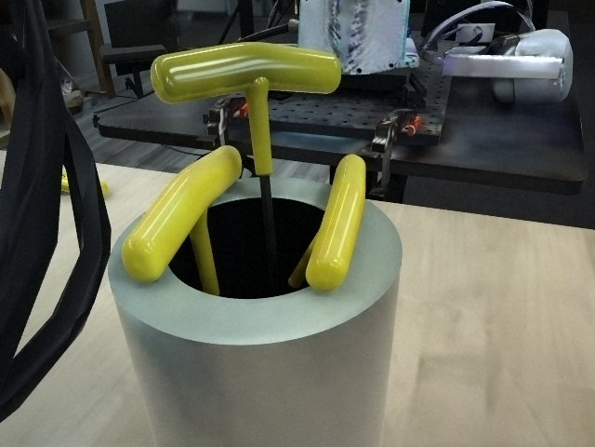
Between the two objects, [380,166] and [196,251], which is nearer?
[196,251]

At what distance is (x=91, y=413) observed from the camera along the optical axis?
297mm

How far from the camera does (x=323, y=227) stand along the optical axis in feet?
0.508

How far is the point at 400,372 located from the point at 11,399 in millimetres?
284

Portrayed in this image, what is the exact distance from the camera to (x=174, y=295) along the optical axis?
0.148 meters

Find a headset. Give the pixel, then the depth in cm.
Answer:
(548, 60), 60.5 cm

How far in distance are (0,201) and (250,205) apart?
0.140 m

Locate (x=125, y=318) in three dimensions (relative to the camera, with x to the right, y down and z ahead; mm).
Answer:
(-52, 28, 148)

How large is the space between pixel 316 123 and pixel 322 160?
5.8 centimetres

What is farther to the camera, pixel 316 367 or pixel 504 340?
pixel 504 340

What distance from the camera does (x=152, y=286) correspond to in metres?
0.152

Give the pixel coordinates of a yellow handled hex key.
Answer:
(161,227)

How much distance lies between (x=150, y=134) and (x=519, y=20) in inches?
28.90

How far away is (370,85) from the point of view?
64.1cm

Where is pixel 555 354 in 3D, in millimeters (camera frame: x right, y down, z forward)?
(173, 88, 330)

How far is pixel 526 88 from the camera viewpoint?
0.627 metres

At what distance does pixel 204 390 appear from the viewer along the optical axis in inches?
5.60

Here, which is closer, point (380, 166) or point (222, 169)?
point (222, 169)

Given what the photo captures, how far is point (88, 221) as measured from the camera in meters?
0.080
